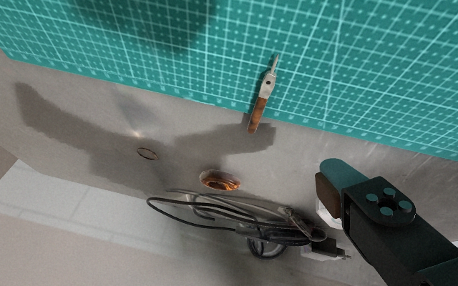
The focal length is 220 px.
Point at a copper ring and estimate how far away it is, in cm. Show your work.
Location: (227, 180)
Edge pixels: (199, 175), (240, 185)
Size in the image = √((240 − 199)² + (185 − 175)²) = 42 px
Actual size ≈ 4.5 cm
Depth = focal length × actual size ÷ size in the image = 220 × 4.5 ÷ 42 = 23.6 cm
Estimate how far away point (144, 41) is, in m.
0.123
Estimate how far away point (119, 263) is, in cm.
36.7
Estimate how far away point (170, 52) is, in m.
0.125
